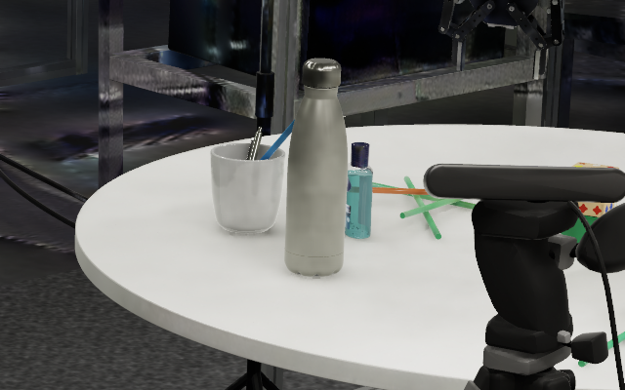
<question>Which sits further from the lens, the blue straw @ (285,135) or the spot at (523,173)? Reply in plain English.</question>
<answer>The blue straw @ (285,135) is farther.</answer>
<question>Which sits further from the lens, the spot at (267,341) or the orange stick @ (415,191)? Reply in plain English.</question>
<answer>The orange stick @ (415,191) is farther.</answer>
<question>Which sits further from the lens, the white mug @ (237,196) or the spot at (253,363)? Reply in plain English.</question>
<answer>The spot at (253,363) is farther.</answer>
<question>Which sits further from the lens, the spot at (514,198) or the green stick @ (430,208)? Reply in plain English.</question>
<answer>The green stick @ (430,208) is farther.</answer>
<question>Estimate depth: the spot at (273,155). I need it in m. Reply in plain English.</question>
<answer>It's about 3.1 metres away.</answer>
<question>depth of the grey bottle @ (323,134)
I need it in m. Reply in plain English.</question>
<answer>It's 2.9 metres away.</answer>
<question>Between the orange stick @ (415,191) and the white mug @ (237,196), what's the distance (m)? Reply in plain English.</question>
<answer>About 0.3 metres apart.</answer>
